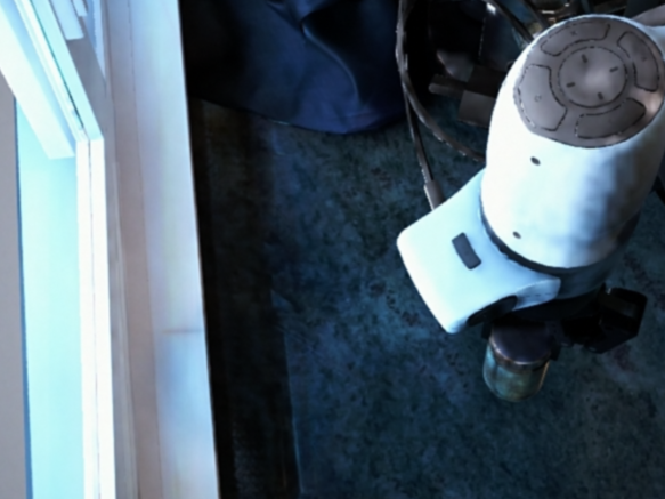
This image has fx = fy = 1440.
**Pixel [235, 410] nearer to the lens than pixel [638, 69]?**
no

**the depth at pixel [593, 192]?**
694 mm

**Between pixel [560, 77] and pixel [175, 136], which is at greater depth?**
pixel [175, 136]

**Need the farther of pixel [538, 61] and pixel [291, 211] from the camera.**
pixel [291, 211]

